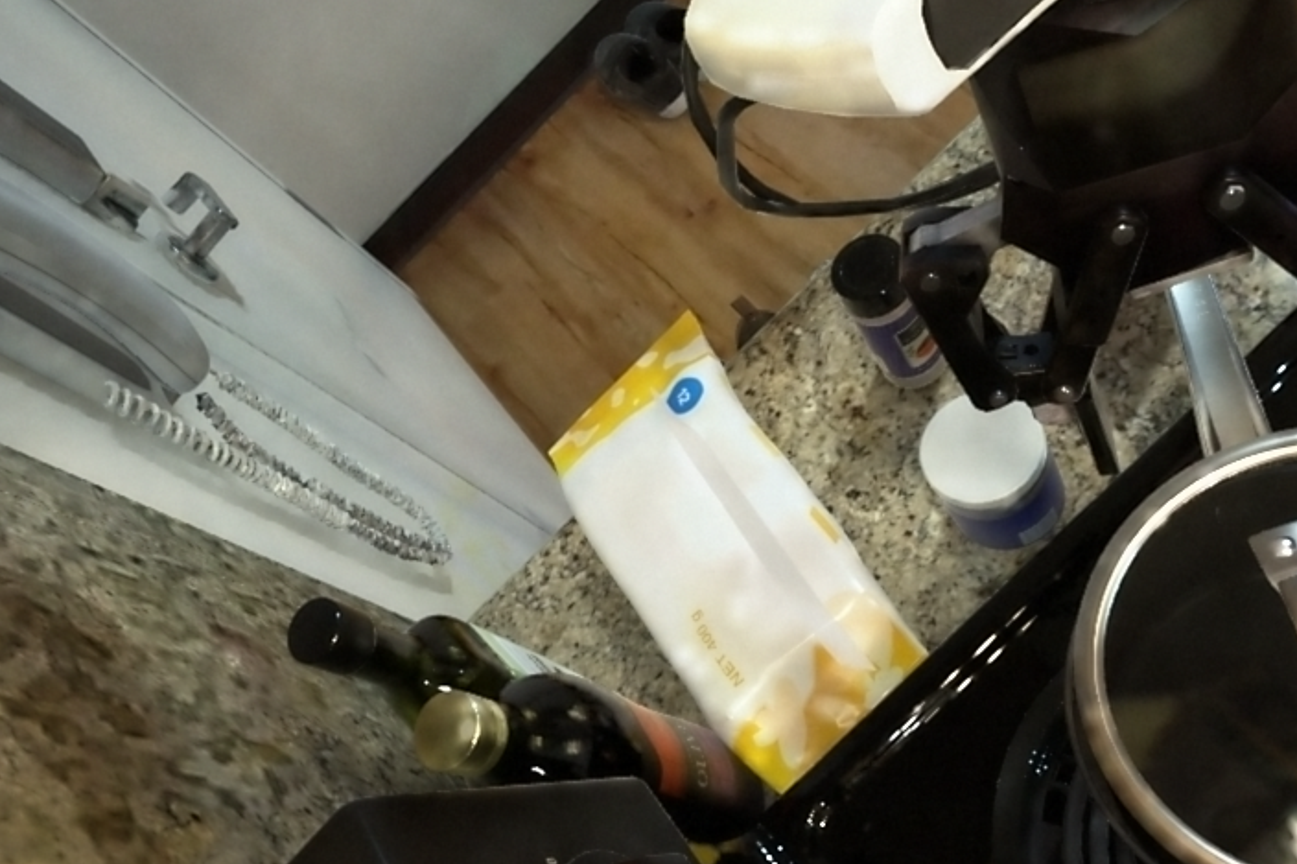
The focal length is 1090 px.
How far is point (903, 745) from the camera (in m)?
0.573
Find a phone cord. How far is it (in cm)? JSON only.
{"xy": [225, 457], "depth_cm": 67.6}
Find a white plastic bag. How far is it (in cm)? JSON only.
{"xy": [802, 599], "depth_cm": 60.1}
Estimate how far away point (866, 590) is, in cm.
61.3
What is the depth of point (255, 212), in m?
1.492
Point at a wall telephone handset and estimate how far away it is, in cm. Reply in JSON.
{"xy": [102, 291], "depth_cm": 60.0}
